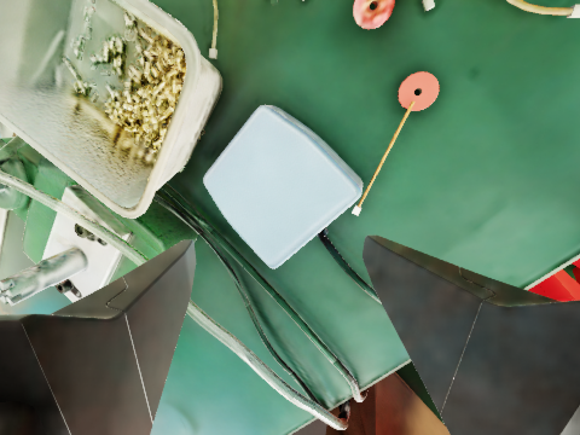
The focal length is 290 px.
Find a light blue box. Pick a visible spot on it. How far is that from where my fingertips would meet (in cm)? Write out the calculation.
Where the fingertips would meet: at (279, 250), depth ~ 11.3 cm
Light blue box: at (253, 181), depth ~ 18.6 cm
Ahead = object depth - fingertip depth = 18.6 - 11.3 = 7.3 cm
Right of the fingertips ~ -1.1 cm
Down from the fingertips ~ -3.6 cm
Total distance = sqrt(ahead**2 + right**2 + down**2) = sqrt(7.3**2 + (-1.1)**2 + (-3.6)**2) = 8.2 cm
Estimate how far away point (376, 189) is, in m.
0.19
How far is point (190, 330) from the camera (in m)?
0.29
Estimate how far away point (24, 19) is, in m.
0.21
